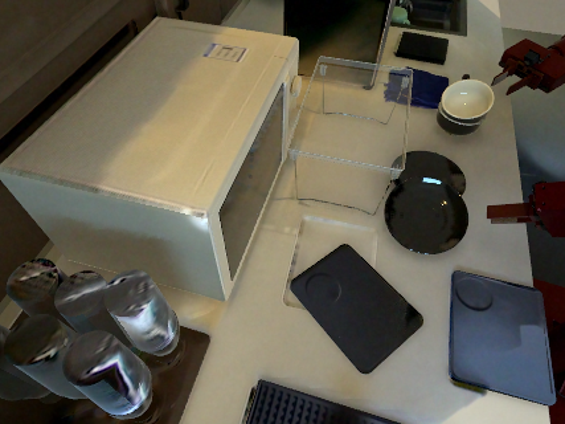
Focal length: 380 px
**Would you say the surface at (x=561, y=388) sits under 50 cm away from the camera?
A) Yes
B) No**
B) No

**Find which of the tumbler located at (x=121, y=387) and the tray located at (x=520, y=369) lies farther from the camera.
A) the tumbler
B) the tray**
B) the tray

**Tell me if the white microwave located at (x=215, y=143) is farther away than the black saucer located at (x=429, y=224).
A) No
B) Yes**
A) No

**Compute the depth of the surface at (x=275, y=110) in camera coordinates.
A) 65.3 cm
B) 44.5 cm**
A) 65.3 cm

